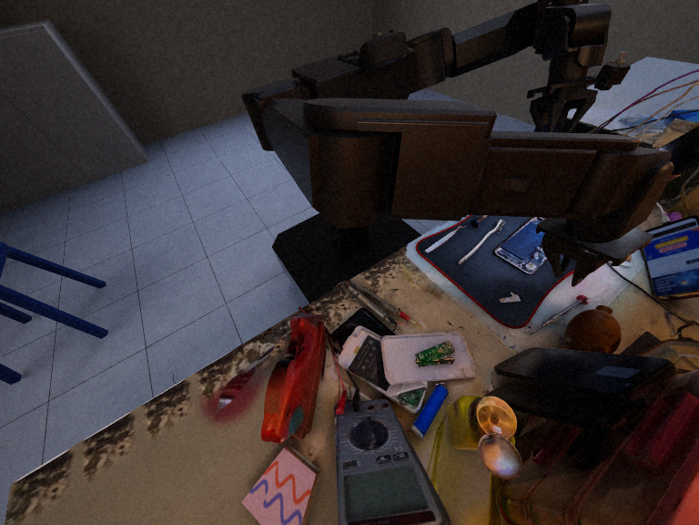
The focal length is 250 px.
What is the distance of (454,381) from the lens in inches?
14.37

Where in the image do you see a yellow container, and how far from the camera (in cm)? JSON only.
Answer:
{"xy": [491, 428], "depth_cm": 25.0}

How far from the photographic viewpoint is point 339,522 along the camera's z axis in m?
0.188

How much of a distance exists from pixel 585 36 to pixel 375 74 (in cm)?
36.2

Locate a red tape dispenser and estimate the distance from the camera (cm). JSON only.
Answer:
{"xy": [290, 415], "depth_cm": 29.0}

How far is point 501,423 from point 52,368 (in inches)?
72.69

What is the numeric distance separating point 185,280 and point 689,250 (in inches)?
72.15

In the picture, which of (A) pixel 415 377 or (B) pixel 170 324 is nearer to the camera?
(A) pixel 415 377

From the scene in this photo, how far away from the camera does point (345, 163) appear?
0.712 ft

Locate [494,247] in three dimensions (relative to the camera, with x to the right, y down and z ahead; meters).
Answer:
(0.292, -0.030, 0.504)

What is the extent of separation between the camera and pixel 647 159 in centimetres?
23.9

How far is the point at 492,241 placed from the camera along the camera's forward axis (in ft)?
1.683

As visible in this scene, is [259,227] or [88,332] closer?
[88,332]

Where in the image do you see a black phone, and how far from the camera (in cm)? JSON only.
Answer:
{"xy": [621, 387], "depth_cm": 21.4}

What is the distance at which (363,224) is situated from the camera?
0.850ft

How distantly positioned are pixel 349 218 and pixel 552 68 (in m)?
0.536

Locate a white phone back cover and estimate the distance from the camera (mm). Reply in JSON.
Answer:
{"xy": [404, 361], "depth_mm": 370}

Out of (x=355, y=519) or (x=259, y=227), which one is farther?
(x=259, y=227)

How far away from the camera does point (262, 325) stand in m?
1.228

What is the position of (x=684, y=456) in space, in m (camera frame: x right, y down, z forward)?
(0.202, 0.116, 0.151)

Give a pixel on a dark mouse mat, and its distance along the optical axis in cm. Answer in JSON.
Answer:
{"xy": [478, 283], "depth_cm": 45.7}

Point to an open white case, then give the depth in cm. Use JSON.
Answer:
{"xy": [368, 358], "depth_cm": 38.0}

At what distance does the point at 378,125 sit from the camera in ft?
0.674
